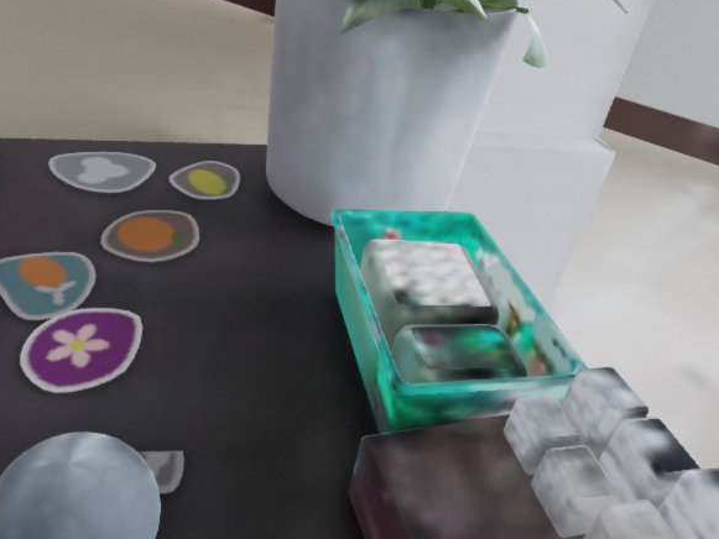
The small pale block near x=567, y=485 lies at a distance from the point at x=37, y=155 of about 43.4 cm.
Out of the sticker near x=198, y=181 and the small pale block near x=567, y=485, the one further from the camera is the sticker.
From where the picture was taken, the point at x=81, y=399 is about 29.5 cm away.
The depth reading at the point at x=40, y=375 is 30.1 cm.
